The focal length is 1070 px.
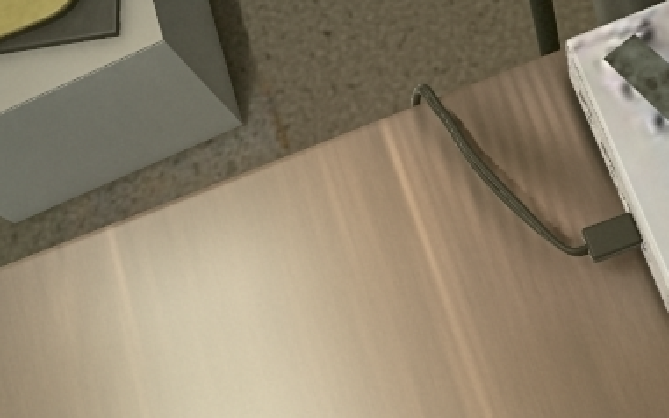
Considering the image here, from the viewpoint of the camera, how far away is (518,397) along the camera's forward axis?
537mm

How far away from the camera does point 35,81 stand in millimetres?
1368

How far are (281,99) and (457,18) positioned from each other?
28.5 cm

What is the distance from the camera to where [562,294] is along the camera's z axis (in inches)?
21.50

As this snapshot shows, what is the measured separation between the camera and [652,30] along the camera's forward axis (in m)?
0.526

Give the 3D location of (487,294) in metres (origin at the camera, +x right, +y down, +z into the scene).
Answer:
(0.080, 0.044, 0.556)

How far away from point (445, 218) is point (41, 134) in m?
0.989

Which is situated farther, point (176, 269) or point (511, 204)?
point (176, 269)

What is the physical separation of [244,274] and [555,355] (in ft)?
0.573

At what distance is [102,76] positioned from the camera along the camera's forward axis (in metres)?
1.369

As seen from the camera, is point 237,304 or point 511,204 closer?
point 511,204

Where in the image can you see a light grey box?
[69,60]

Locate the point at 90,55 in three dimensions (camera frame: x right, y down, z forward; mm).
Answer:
(-305, -192, 1359)

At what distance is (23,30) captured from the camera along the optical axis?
53.82 inches

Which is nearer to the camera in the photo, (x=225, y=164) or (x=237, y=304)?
(x=237, y=304)

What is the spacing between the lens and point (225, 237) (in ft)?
1.982

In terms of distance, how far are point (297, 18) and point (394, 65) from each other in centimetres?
17.6

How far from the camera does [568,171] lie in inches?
22.21
